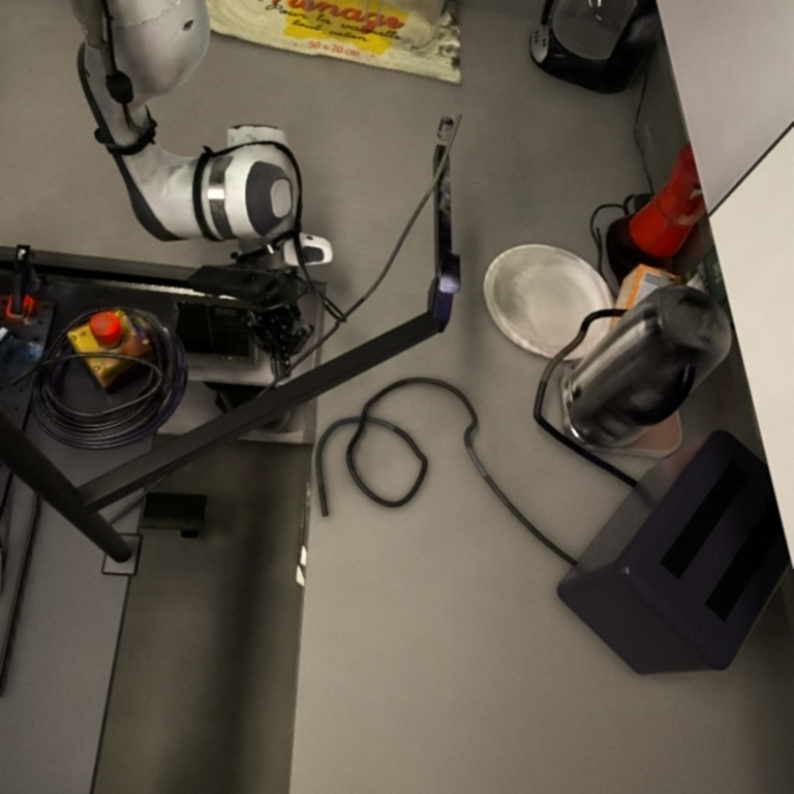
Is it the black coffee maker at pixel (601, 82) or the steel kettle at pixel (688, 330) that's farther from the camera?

The black coffee maker.

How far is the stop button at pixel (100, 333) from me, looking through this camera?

About 798 mm.

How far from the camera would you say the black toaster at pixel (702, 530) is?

About 770 mm.

